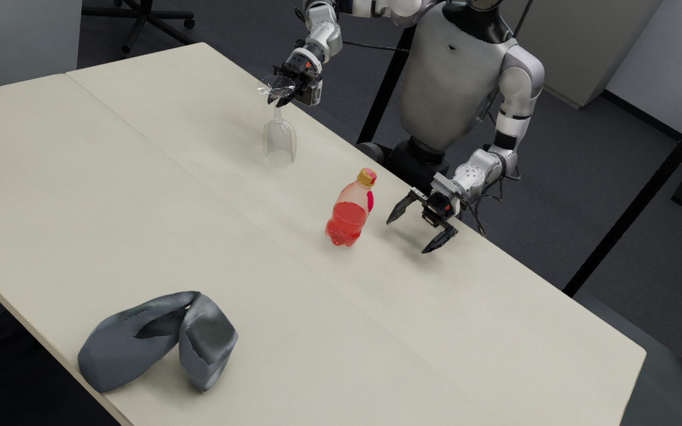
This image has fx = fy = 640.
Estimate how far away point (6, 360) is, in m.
1.606
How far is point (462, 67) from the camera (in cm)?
130.3
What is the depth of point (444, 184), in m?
1.128
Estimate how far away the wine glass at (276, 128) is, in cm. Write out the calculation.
True size ≈ 18.4 cm
Opposite edges: (275, 75), (277, 168)
Size in the image = √((277 − 275)² + (168 − 75)²) = 93 px
Distance from the camera = focal length × true size ÷ size in the image = 640 × 18.4 ÷ 93 = 126.6 cm
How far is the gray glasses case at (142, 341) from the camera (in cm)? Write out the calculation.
True size ≈ 18.3 cm
Opposite edges: (84, 342), (237, 340)
Size in the image = √((237 − 84)² + (342 − 340)²) = 153 px
Distance from the camera = focal length × true size ÷ size in the image = 640 × 18.3 ÷ 153 = 76.5 cm
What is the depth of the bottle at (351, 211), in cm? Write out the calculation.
True size ≈ 6.1 cm
Opposite edges: (334, 204), (366, 218)
Size in the image = √((366 − 334)² + (218 − 204)²) = 35 px
Distance from the camera = focal length × true size ÷ size in the image = 640 × 6.1 ÷ 35 = 111.5 cm
